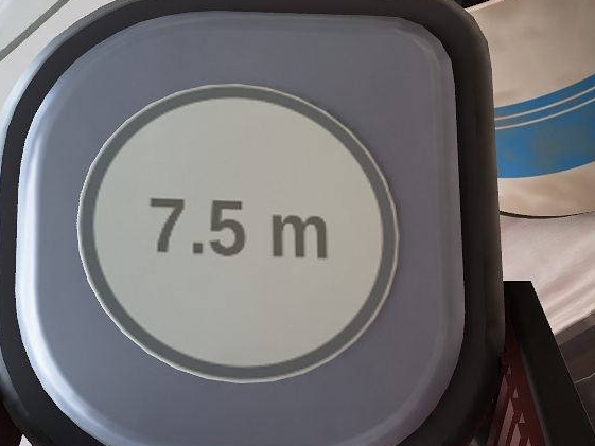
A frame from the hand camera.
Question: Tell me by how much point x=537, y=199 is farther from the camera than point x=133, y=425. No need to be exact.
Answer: 0.23 m

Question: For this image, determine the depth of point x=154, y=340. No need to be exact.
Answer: 0.11 m

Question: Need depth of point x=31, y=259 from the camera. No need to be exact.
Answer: 0.11 m

